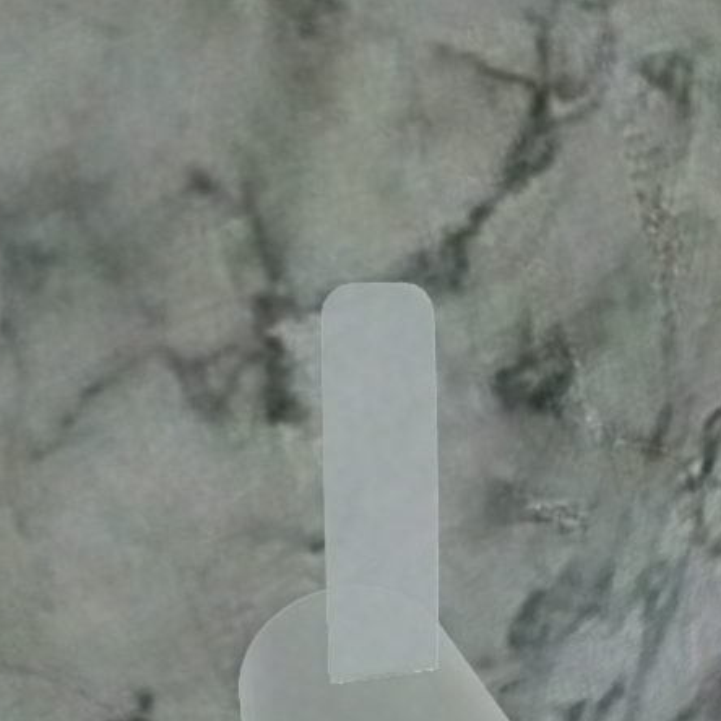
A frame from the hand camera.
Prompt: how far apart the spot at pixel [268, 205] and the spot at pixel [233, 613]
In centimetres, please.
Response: Estimated: 7.5 centimetres.

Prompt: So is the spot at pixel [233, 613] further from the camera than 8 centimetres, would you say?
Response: Yes

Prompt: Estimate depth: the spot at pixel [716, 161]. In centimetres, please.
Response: I'd estimate 13.1 centimetres.

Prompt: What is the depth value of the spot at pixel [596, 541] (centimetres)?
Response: It's 13.6 centimetres away.

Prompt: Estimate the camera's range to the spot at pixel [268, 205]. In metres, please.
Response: Maybe 0.113 metres.

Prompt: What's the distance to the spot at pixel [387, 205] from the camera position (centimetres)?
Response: Its depth is about 11.7 centimetres.

